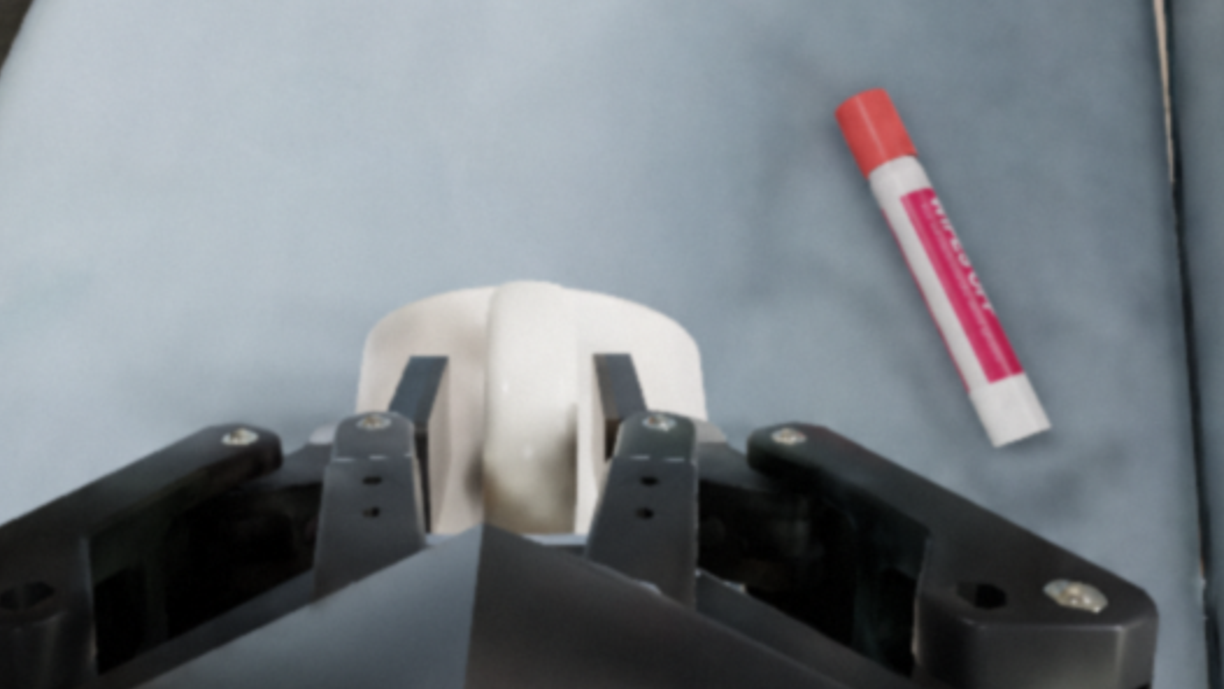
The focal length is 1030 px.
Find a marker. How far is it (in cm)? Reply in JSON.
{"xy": [948, 282], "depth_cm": 31.3}
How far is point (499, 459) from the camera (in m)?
0.174
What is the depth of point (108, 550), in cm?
12.4
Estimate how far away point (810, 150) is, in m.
0.346
